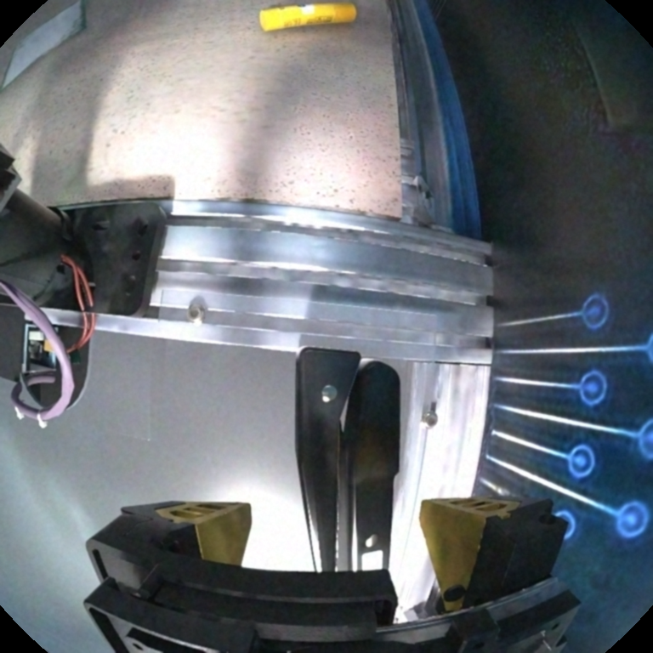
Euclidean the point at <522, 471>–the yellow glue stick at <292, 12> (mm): 416
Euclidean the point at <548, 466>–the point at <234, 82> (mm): 343
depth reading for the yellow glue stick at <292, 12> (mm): 166
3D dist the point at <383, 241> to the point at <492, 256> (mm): 85
